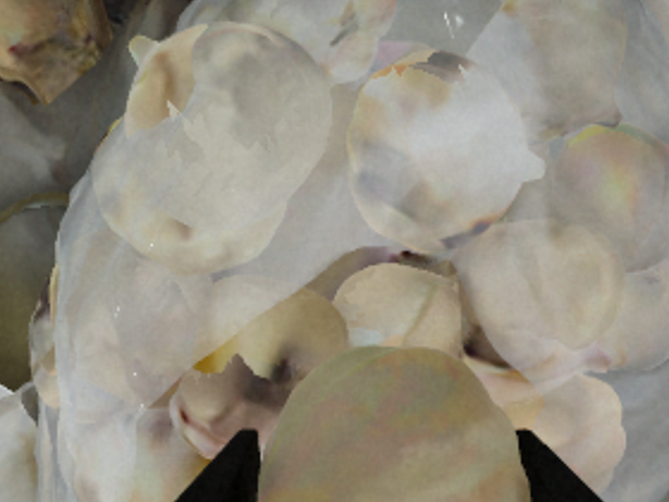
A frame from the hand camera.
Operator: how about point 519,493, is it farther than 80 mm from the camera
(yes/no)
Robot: Yes.
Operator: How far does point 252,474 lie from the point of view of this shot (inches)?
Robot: 5.0 in.
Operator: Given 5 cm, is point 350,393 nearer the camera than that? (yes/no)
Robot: No.
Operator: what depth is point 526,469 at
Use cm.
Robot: 12.0 cm.
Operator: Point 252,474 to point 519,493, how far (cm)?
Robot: 4.3 cm.
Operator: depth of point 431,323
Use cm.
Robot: 21.0 cm.
